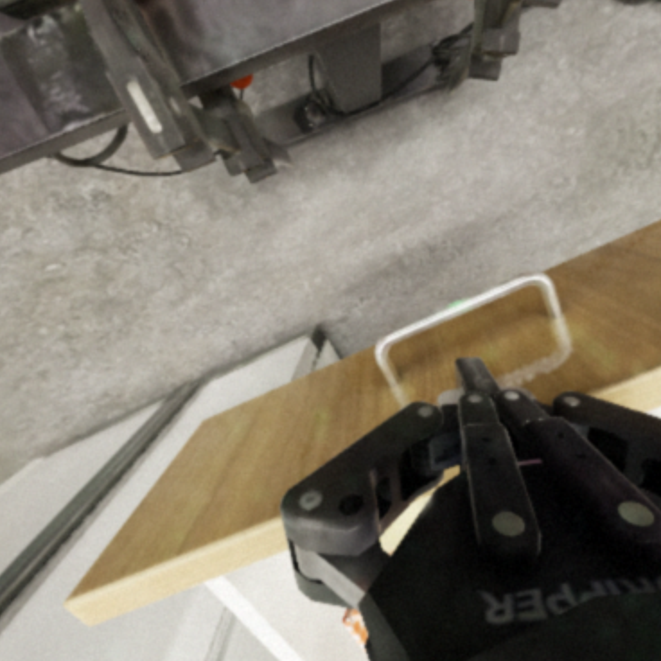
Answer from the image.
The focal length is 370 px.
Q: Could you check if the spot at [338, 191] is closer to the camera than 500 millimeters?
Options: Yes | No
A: No
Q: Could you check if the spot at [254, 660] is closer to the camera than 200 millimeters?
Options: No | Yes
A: No
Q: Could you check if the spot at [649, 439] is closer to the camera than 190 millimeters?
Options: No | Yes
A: Yes
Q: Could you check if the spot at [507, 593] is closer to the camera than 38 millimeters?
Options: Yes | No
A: No
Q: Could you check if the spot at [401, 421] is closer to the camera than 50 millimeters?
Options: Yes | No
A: No
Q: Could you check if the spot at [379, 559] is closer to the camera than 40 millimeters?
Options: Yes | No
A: No
